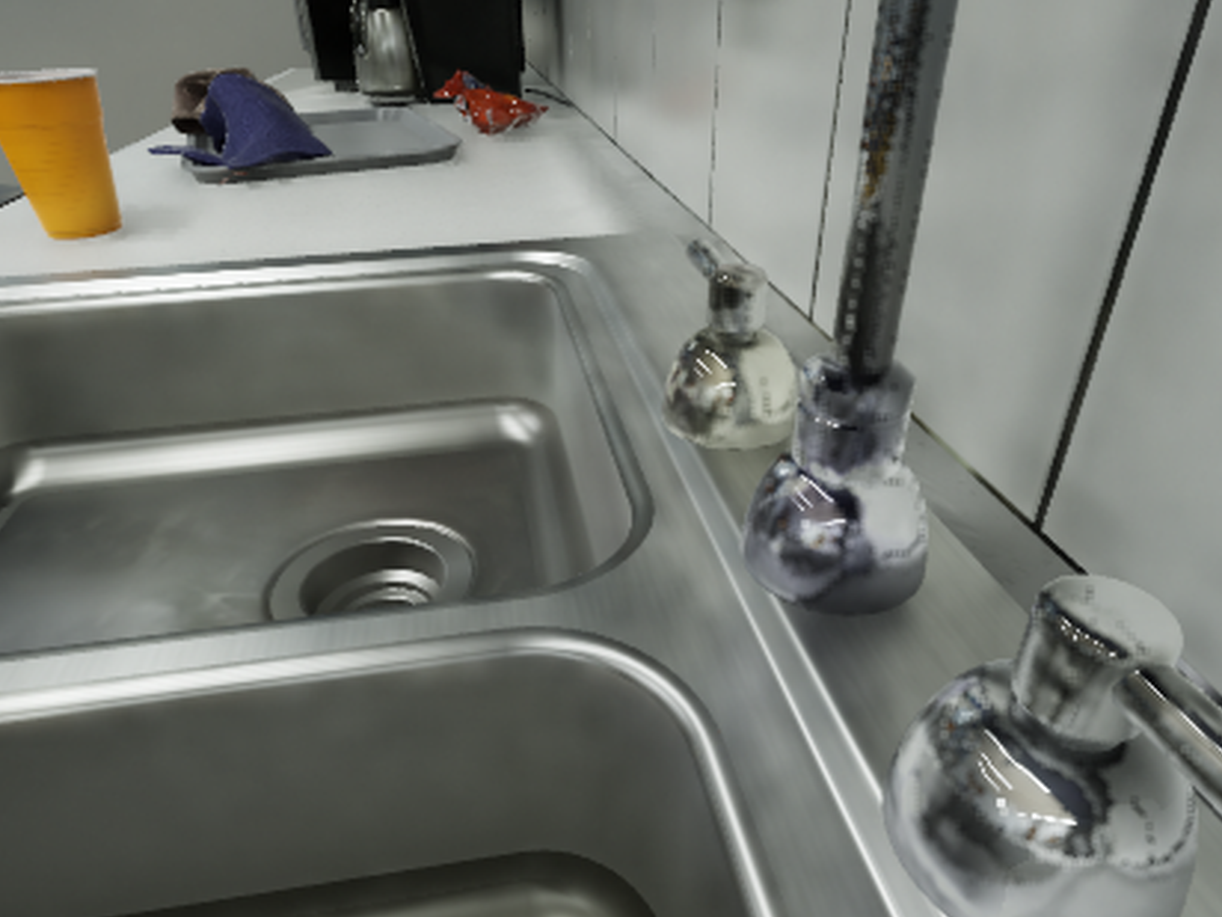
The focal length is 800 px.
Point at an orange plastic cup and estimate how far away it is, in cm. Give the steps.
Position in the image: (54, 111)
Edges: (28, 71), (58, 240)
Apparent size = √((58 − 28)² + (240 − 71)²) = 172 px
True size ≈ 13.8 cm
Depth = focal length × true size / apparent size = 800 × 13.8 / 172 = 64.2 cm
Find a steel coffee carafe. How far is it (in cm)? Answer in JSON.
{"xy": [390, 48], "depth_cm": 133.3}
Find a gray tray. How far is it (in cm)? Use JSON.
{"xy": [407, 143], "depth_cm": 100.7}
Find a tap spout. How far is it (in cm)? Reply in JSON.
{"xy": [903, 102], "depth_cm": 18.4}
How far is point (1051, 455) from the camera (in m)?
0.262
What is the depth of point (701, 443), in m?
0.325
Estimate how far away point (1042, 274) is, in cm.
25.7
